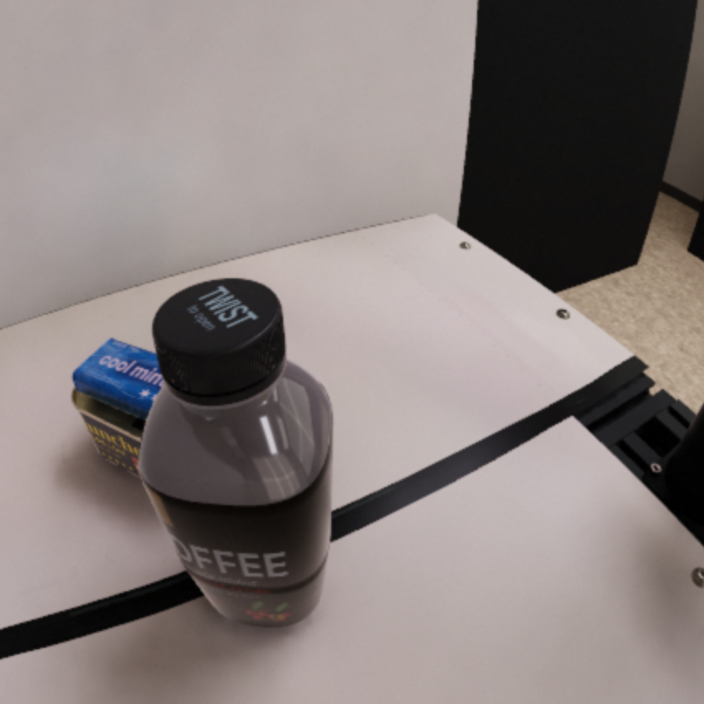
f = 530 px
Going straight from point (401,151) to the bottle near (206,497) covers 47.2 cm.
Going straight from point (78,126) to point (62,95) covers 3.1 cm.
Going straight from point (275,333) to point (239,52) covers 35.9 cm.
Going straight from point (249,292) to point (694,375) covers 196.2 cm.
